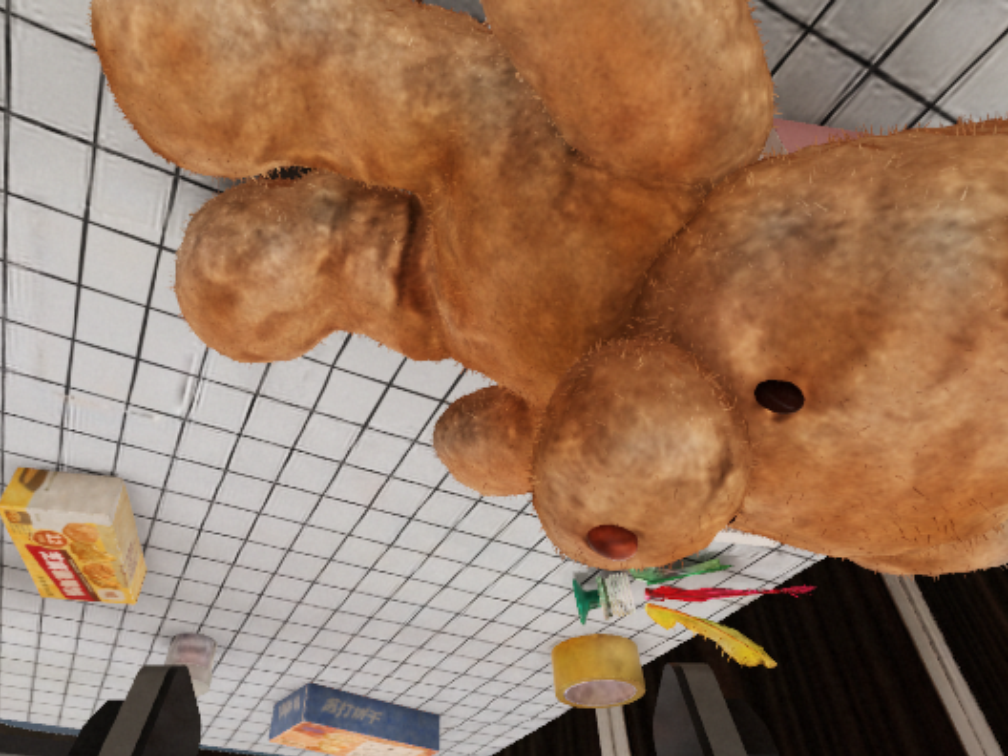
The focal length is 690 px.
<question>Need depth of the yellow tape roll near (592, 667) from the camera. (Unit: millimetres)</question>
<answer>Around 718 mm.</answer>
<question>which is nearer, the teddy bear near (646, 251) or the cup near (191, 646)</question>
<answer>I'd say the teddy bear.</answer>
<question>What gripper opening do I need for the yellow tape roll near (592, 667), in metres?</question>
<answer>I'd put it at 0.093 m.</answer>
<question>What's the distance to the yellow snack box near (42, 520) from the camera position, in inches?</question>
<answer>Its depth is about 20.1 in.</answer>
